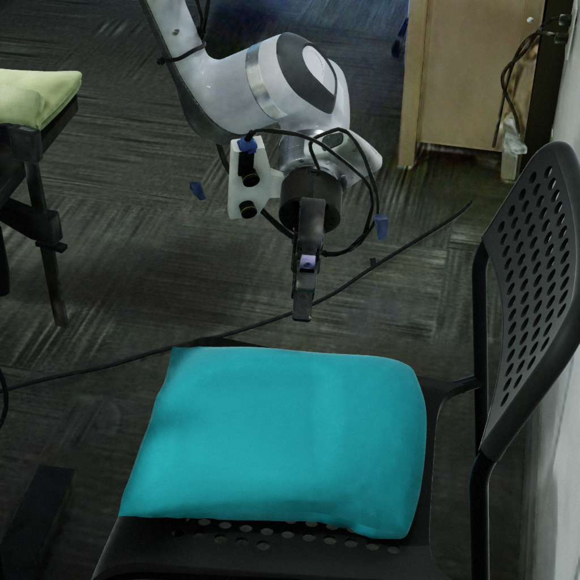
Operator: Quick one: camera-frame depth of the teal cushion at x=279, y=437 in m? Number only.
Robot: 1.110
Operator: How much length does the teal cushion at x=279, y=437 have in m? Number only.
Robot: 0.290
